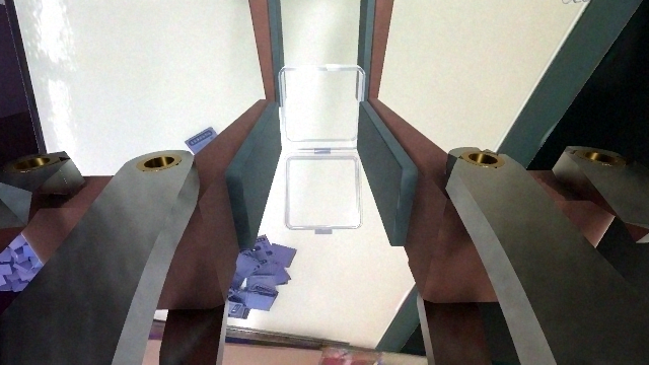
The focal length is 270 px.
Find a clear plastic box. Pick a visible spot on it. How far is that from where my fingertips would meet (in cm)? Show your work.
Where the fingertips would meet: pixel (319, 126), depth ≈ 10.7 cm
Clear plastic box: pixel (305, 111), depth ≈ 13.4 cm
Forward = object depth - fingertip depth = 13.4 - 10.7 = 2.7 cm
Right of the fingertips ≈ -0.7 cm
Down from the fingertips ≈ -1.3 cm
Straight-line distance = sqrt(forward^2 + right^2 + down^2) = sqrt(2.7^2 + (-0.7)^2 + (-1.3)^2) = 3.1 cm
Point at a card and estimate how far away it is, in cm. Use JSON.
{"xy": [254, 301], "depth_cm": 36.8}
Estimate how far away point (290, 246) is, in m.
0.332
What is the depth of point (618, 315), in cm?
1.9
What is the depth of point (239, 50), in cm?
22.8
